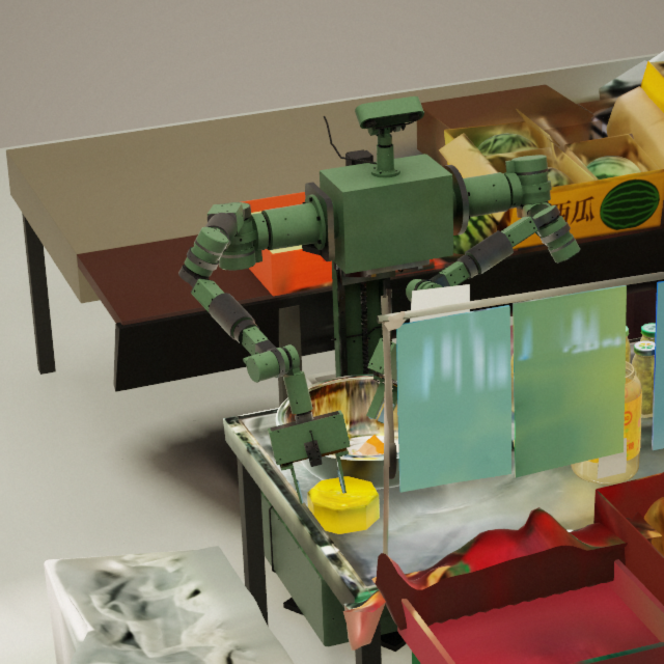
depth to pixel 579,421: 13.0 feet
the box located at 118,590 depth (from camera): 14.8 feet
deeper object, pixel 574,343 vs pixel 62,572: pixel 62,572
